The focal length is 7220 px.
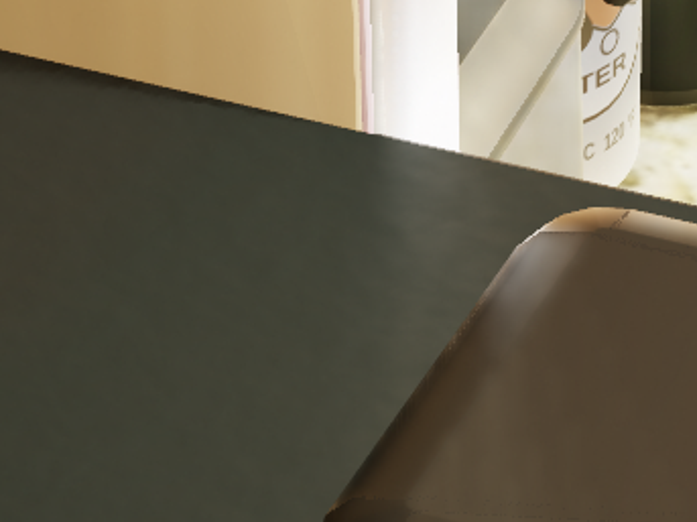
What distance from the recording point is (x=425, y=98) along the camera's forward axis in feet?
2.058

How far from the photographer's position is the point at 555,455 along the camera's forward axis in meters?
0.575

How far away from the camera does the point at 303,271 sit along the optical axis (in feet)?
1.977

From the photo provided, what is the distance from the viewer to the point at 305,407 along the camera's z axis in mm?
587

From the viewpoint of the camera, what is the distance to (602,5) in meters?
2.030

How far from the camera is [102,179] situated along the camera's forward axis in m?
0.614

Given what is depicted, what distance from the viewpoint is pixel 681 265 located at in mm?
596

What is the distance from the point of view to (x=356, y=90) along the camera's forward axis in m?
0.617

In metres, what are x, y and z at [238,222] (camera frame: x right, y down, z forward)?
(-0.009, -0.003, 0.608)

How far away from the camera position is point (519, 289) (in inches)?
23.41
